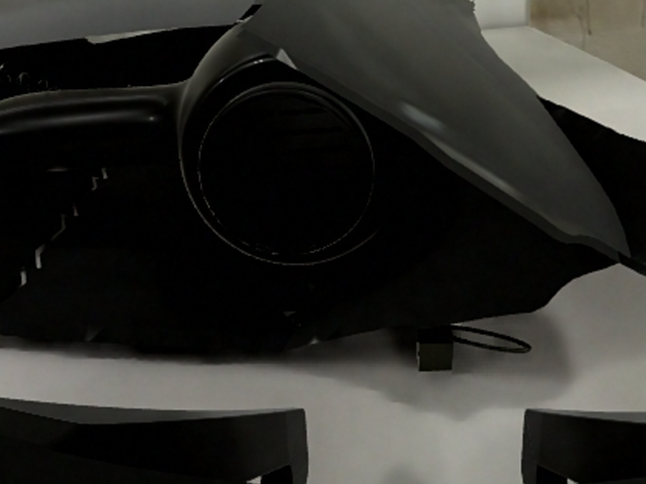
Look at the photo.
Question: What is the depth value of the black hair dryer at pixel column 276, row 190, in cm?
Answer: approx. 15.8cm

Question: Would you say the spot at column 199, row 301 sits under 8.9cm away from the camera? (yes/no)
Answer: no

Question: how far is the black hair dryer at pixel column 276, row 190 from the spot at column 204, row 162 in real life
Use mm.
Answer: approx. 21mm

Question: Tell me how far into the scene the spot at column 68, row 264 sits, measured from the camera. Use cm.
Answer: approx. 23.4cm

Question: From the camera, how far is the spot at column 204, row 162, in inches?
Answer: approx. 6.0in

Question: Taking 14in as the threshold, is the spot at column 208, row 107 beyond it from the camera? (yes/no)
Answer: no

